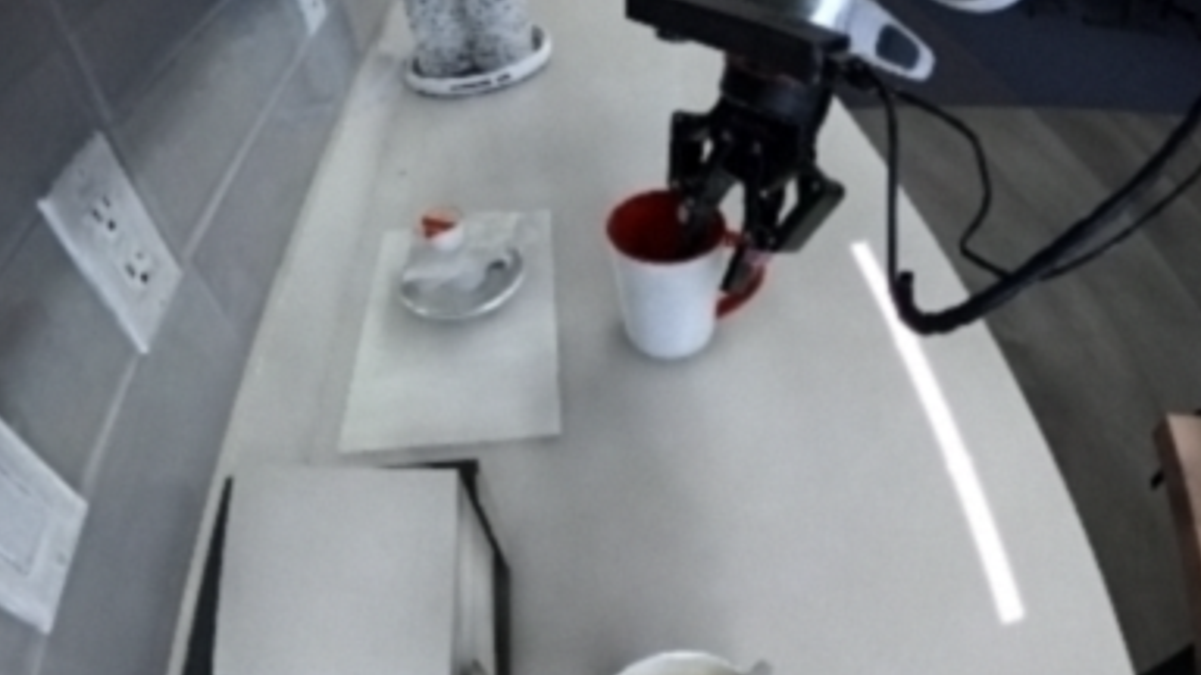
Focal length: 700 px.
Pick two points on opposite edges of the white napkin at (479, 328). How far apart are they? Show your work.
Actual span: about 18.2 cm
Endpoints: (360, 336), (556, 324)
Span in the image = sqrt((556 - 360)^2 + (336 - 324)^2) = 196 px
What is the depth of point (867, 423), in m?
0.49
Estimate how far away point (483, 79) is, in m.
0.90
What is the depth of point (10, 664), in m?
0.22
